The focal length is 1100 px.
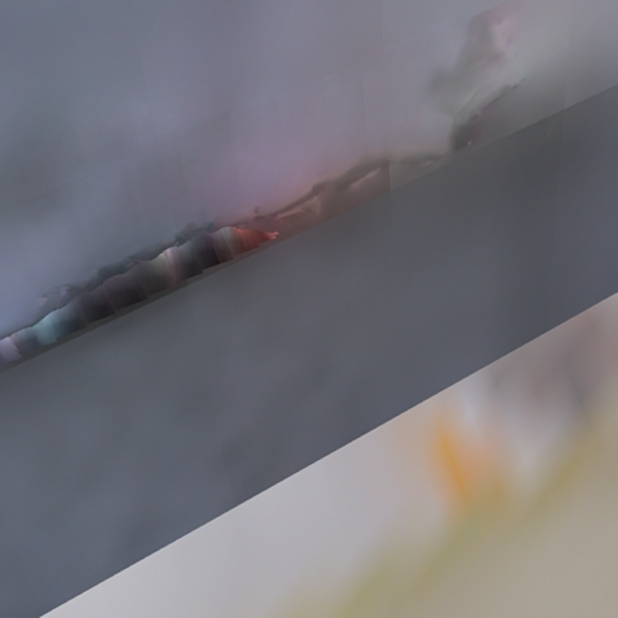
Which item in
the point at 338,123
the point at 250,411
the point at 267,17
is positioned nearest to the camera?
the point at 267,17

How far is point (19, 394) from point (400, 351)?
0.979m

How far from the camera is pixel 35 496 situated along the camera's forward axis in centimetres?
226.3

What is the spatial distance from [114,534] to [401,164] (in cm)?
103.6

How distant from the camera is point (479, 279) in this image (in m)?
2.719

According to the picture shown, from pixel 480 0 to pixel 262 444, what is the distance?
1108mm

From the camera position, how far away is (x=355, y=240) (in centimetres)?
239.6

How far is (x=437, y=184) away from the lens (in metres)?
2.449

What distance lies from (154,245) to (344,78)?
49.1 centimetres

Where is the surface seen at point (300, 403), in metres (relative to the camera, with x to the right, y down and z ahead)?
(-0.019, 0.221, 2.584)

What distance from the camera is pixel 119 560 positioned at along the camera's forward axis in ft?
8.259

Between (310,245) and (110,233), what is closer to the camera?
(110,233)

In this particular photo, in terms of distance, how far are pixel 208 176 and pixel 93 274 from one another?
283mm

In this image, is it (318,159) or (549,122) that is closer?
(318,159)

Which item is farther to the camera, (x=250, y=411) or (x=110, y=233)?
(x=250, y=411)

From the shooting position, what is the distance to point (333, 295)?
245.0 centimetres

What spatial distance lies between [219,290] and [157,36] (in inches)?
22.79

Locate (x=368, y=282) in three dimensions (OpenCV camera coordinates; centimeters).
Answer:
(13.5, -6.0, 249.2)

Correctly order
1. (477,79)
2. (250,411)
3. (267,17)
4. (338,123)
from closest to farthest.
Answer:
(267,17) < (338,123) < (477,79) < (250,411)

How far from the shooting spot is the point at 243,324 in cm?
233.9

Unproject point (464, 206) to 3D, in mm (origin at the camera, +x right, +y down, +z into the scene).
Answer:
(360, -238, 2540)

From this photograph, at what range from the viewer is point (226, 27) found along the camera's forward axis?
1.925 m

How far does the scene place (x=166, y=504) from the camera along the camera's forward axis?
2.507 metres
